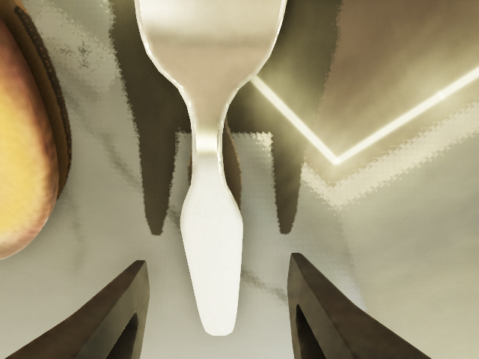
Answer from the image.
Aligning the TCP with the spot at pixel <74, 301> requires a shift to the left.
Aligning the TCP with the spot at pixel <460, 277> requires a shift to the right.
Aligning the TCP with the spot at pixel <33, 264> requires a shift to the left.
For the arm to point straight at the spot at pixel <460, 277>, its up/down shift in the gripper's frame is 1.6 cm down.
